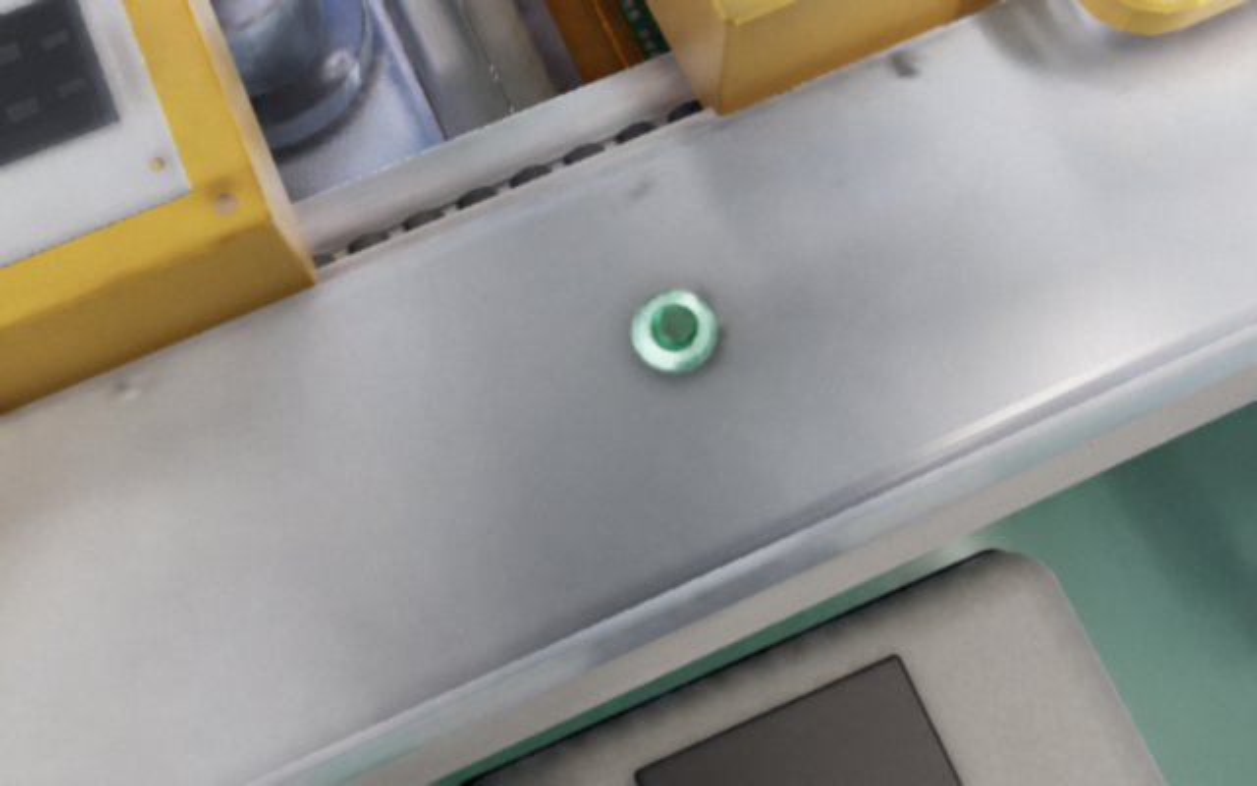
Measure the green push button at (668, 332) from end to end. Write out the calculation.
Real size ≈ 2.0 cm
Edge pixels: (632, 332), (716, 332)
Size in the image = 716 - 632 = 84 px
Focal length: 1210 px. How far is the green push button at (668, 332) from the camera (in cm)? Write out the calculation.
Distance = focal length × real size / size in the image = 1210 × 2.0 / 84 = 28.8 cm
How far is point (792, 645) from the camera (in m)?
0.861
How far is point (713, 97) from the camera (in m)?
0.319
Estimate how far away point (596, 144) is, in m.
0.334
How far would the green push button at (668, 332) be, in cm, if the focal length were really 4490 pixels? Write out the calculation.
Distance = focal length × real size / size in the image = 4490 × 2.0 / 84 = 106.9 cm
